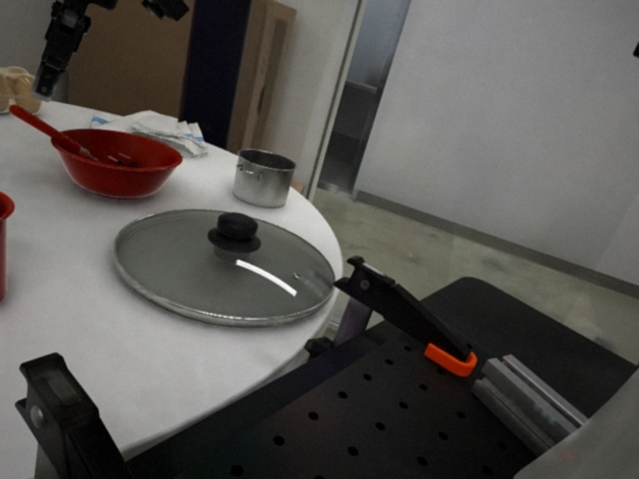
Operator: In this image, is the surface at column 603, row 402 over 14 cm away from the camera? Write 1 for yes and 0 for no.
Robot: 1
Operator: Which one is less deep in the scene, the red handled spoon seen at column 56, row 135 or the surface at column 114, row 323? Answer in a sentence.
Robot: Comparing how far the red handled spoon seen at column 56, row 135 and the surface at column 114, row 323 are from the camera, the nearer is the surface at column 114, row 323.
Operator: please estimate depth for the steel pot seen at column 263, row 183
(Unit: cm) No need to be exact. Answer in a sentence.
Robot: As far as I can tell, the steel pot seen at column 263, row 183 is 69 cm from the camera.
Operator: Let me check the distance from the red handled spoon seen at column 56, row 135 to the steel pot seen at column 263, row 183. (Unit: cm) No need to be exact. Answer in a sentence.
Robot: The red handled spoon seen at column 56, row 135 and the steel pot seen at column 263, row 183 sit about 28 cm from each other.
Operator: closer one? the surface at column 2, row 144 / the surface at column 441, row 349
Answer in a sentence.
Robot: Between the surface at column 2, row 144 and the surface at column 441, row 349, the one more in the foreground is the surface at column 441, row 349.
